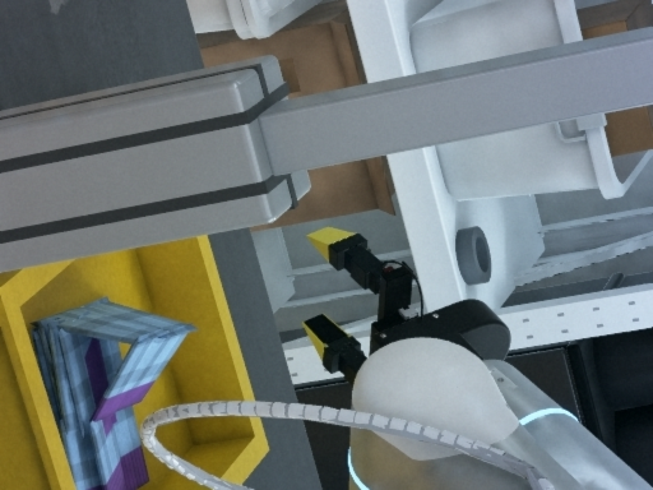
From the point at 404,107, how far is the tape roll at 478,250 (metres)?
Answer: 2.48 m.
Tell me: the point at 343,461 or the point at 135,445, which is nearer the camera?
Answer: The point at 135,445.
Judging by depth only, is the tape roll at 478,250 nearer to the viewer than the point at 225,451? True or false?
Answer: False.
